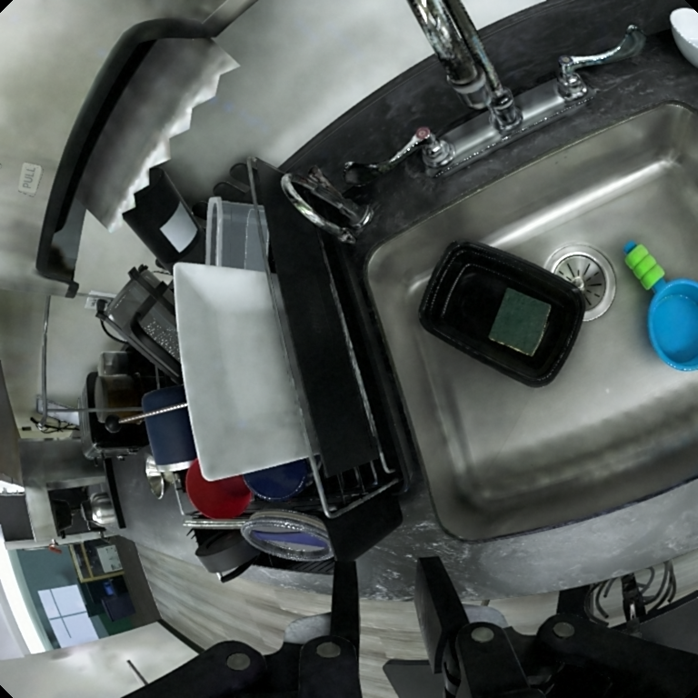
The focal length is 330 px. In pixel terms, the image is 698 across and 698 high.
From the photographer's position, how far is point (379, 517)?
0.308 m

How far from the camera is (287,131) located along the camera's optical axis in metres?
0.350

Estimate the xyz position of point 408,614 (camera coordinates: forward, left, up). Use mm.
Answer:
(1223, -284, -1267)

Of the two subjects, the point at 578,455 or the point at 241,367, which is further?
the point at 578,455

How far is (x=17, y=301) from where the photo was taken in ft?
1.350

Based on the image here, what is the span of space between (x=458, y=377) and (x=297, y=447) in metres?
0.314

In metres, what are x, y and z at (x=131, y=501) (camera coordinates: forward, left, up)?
(1.015, 0.848, -0.593)

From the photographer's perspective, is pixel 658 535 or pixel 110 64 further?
pixel 658 535

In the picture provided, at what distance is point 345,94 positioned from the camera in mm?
316

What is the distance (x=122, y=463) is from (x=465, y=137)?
4.801 feet

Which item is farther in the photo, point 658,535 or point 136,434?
point 136,434

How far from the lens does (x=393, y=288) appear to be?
52.6 centimetres

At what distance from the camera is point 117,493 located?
3.731 ft

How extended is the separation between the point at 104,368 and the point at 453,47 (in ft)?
2.811

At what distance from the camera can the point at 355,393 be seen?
0.332 meters

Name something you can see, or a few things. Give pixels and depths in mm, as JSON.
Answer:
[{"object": "black dish drying rack", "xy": [339, 432], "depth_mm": 291}, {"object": "blue scoop", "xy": [668, 336], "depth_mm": 308}, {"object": "faucet handle", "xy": [349, 174], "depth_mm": 336}, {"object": "clear round lid", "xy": [265, 525], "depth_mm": 244}, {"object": "faucet spout", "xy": [467, 82], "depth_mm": 137}]

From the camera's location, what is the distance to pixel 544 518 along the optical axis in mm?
316

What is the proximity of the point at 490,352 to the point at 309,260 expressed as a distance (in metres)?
0.283
